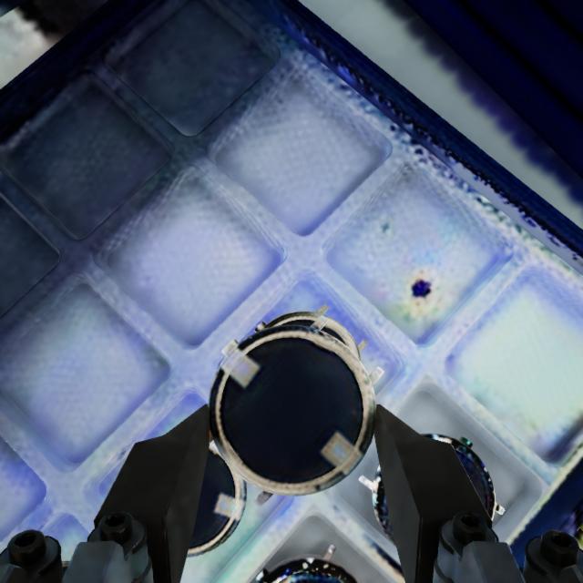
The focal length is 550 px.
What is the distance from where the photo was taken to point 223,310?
229mm

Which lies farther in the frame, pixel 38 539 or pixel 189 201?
pixel 189 201

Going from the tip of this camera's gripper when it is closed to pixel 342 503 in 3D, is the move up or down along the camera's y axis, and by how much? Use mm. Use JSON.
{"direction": "down", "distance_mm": 47}

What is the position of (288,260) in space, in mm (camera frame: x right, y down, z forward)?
(-1, -12, 224)

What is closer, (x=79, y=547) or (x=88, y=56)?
(x=79, y=547)

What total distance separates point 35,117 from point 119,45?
5.0 cm

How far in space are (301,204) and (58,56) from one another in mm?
125

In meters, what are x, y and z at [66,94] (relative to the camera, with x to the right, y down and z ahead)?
(-0.100, -0.088, 0.245)

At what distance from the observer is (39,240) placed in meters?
0.24

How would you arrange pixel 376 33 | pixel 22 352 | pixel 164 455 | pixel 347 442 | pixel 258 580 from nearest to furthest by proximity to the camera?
pixel 164 455
pixel 347 442
pixel 258 580
pixel 22 352
pixel 376 33

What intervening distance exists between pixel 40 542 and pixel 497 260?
7.93 inches

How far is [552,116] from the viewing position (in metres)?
0.24

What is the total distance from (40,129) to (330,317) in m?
0.15

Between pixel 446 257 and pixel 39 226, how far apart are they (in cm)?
17.0

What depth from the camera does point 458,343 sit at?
226 millimetres

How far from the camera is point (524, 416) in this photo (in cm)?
22.0

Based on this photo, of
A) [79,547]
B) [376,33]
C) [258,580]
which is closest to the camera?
[79,547]

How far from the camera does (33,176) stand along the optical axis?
0.24 meters

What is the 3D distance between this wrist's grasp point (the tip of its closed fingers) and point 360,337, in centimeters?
7.7

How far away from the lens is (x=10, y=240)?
0.24 metres

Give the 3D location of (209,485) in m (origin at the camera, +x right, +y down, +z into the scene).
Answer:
(-0.030, 0.071, 0.202)

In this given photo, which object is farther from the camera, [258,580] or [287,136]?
[287,136]

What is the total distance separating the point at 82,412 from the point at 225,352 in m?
0.10

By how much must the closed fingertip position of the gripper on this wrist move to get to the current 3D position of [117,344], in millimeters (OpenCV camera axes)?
(-72, -11, 69)

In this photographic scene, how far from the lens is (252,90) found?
240 mm

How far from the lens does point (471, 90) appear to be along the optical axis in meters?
0.27

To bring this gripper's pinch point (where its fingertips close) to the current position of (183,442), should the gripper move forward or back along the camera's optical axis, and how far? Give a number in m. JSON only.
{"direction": "back", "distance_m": 0.035}
